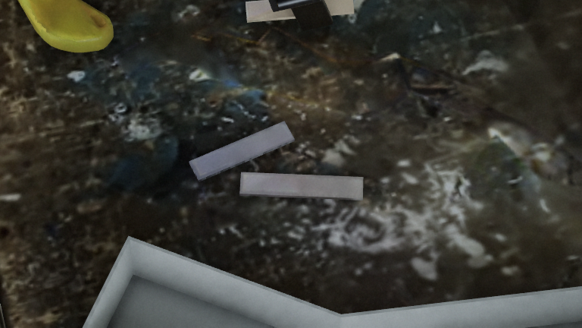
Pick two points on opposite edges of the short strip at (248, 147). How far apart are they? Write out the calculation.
Physical size ≈ 6.9 cm
Edge pixels: (194, 171), (290, 130)
Apparent size = √((290 − 194)² + (171 − 130)²) = 104 px
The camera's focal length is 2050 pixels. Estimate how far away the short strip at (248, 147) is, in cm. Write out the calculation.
Depth = focal length × physical size / apparent size = 2050 × 6.9 / 104 = 136.0 cm
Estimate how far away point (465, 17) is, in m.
1.408
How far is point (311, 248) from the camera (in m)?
1.303
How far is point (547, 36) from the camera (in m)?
1.404
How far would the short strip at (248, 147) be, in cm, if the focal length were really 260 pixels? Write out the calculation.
Depth = focal length × physical size / apparent size = 260 × 6.9 / 104 = 17.2 cm
